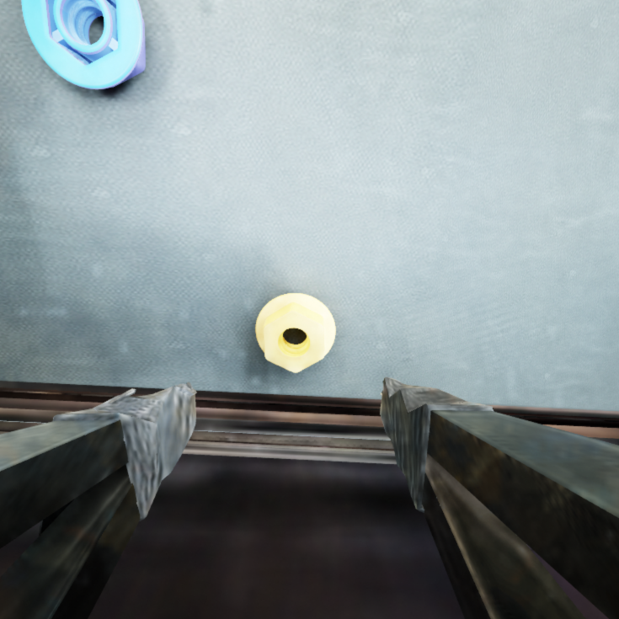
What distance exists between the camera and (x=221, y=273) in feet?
0.414

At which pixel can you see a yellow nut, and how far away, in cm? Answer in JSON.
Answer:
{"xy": [308, 312], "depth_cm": 12.3}

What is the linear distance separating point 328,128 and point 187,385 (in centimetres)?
9.7

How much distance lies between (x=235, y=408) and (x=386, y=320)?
0.079m

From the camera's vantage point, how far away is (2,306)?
0.434ft

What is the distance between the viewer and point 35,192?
4.59 inches

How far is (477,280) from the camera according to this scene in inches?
4.95

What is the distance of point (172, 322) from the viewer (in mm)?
134

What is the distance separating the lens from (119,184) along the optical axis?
115mm

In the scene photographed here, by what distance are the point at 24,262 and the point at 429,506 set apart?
6.53 inches

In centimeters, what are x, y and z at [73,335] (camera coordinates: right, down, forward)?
(-10.5, 1.1, 13.6)

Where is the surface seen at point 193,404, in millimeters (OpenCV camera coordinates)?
(-32, 26, 85)

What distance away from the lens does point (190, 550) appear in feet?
0.338

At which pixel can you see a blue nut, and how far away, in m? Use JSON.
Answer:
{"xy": [64, 45], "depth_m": 0.093}

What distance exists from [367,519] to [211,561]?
5.6 cm

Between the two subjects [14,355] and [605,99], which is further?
[14,355]

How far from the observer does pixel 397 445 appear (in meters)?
0.076

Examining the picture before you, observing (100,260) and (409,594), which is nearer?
(409,594)
